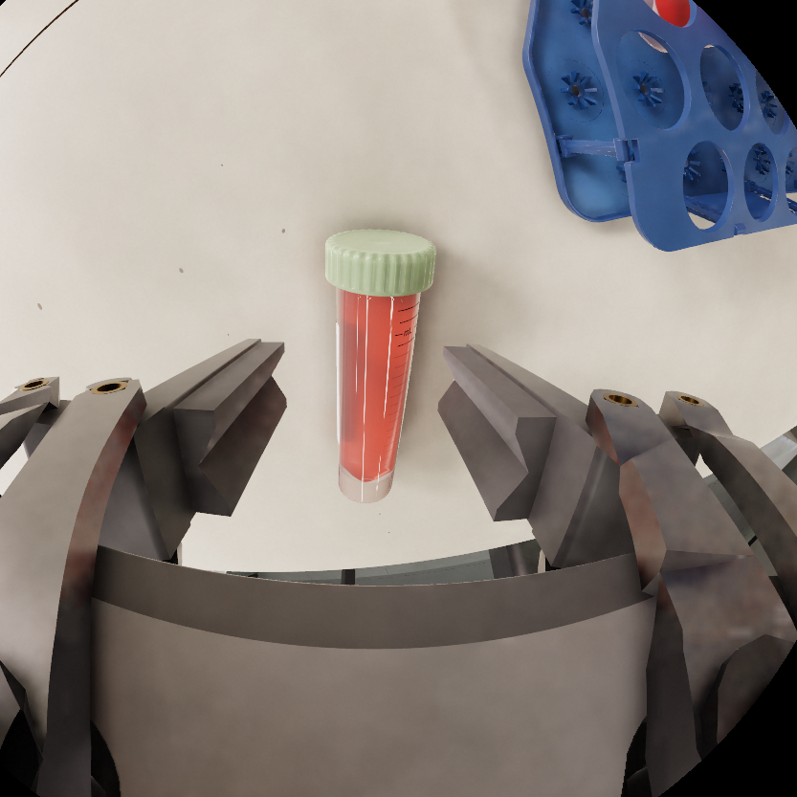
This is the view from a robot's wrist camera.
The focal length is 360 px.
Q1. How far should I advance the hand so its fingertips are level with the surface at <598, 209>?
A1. ~12 millimetres.

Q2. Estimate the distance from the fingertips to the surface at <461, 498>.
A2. ~135 millimetres.

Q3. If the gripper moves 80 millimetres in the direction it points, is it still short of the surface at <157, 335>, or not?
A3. No.

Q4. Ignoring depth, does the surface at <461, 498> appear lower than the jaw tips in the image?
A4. Yes.

